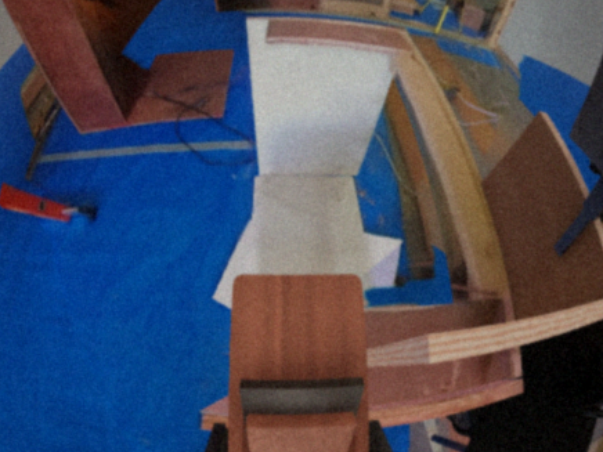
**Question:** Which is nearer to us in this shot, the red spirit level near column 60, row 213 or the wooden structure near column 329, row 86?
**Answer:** wooden structure

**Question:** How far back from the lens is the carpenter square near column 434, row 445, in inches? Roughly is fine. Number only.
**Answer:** 27

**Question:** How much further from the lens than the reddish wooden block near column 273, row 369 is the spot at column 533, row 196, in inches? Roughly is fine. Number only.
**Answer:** 7

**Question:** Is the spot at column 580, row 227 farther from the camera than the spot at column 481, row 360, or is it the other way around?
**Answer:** spot at column 481, row 360

